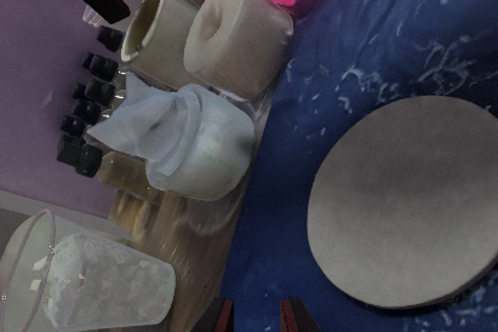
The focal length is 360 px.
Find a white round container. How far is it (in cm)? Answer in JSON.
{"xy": [190, 153], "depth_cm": 24.3}
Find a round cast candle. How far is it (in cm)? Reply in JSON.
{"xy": [218, 39], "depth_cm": 25.4}
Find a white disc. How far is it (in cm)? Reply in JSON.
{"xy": [404, 166], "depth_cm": 16.7}
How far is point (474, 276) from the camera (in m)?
0.13
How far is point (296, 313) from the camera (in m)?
0.12
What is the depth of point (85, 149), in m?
0.34
